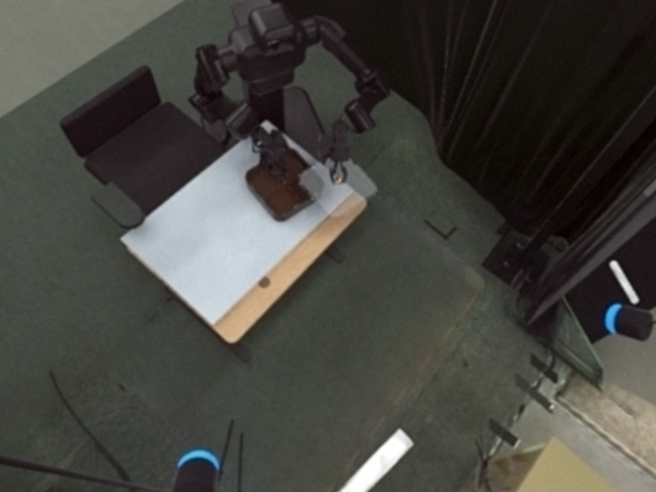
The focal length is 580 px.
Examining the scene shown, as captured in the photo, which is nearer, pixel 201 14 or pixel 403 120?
pixel 403 120

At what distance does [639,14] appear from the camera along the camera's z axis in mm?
1774

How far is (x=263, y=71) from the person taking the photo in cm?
218.9

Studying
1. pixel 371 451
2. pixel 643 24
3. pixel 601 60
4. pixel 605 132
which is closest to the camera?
pixel 643 24

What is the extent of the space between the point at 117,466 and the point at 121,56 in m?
2.25

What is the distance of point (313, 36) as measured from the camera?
219.2cm

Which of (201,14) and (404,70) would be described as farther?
(201,14)

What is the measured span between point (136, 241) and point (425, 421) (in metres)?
1.48

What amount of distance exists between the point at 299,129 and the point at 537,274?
145.3 centimetres

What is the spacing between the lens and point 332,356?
9.070 feet

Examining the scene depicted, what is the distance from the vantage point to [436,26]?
8.865 feet

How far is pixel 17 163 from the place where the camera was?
10.270 feet

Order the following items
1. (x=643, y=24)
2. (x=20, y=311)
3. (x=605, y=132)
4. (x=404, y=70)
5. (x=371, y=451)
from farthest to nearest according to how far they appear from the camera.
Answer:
1. (x=404, y=70)
2. (x=20, y=311)
3. (x=371, y=451)
4. (x=605, y=132)
5. (x=643, y=24)

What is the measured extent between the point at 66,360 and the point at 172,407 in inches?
20.66

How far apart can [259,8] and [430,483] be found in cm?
205.2

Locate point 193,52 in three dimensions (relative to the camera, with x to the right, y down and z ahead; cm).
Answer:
(-79.7, -116.5, 349.7)

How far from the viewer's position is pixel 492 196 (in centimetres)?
307.6

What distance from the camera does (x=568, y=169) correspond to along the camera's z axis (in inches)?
98.94

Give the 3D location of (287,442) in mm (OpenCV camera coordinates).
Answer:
(-171, 854, 2603)

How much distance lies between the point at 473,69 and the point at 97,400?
2.22m

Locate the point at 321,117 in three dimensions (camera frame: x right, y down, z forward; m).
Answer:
(-0.033, -0.744, 3.336)

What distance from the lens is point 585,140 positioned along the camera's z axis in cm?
234.9

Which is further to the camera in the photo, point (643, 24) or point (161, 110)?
point (161, 110)
